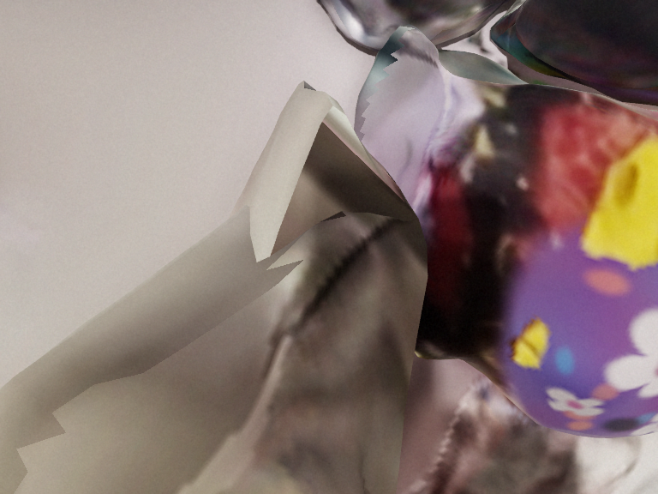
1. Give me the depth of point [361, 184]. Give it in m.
0.151 m
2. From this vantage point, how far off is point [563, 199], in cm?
16.7 cm
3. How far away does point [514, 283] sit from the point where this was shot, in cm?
17.6 cm
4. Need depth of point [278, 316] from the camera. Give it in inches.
4.7 in
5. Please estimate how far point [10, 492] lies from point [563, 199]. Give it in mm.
137 mm
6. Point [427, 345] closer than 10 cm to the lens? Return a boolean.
false
